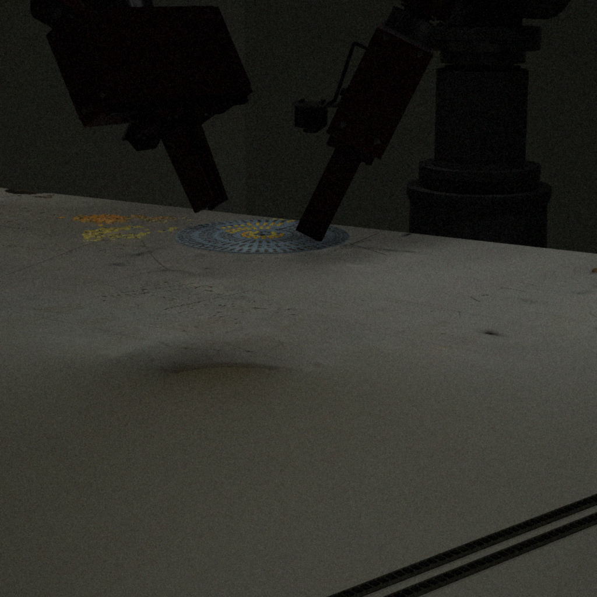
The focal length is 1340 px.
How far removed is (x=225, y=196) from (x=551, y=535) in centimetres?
64.0

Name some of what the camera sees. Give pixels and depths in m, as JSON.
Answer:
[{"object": "long black strip", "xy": [537, 522], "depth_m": 0.510}, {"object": "pale blue round disc", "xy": [258, 239], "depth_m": 1.053}]

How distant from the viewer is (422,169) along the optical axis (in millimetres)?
1477

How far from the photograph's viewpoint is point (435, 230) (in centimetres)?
145.4

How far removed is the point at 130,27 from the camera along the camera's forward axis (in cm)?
107.8

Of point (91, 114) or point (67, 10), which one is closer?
point (91, 114)

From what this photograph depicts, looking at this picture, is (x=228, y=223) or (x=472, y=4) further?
(x=472, y=4)

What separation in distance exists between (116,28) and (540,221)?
58.4 cm

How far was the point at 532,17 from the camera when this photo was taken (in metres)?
1.394

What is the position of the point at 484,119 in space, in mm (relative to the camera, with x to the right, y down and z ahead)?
(198, -191, 1431)

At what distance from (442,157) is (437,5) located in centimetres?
49.1

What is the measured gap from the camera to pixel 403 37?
0.955 m

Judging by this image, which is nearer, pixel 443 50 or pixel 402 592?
pixel 402 592

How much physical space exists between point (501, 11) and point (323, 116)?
1.504 ft

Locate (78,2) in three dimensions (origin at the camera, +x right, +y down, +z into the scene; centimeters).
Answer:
(-23.9, -32.1, 145.3)

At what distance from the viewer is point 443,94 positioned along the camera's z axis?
57.16 inches

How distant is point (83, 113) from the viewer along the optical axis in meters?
1.059

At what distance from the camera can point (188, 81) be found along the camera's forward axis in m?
1.100
